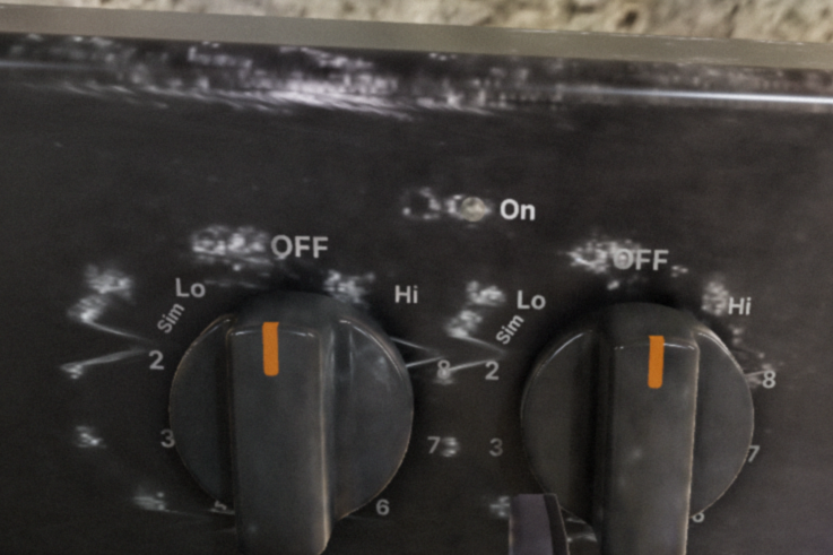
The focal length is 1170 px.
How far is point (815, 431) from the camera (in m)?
0.27
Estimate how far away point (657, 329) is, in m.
0.23
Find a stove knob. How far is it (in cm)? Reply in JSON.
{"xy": [268, 431], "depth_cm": 22.3}
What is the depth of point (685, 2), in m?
0.32
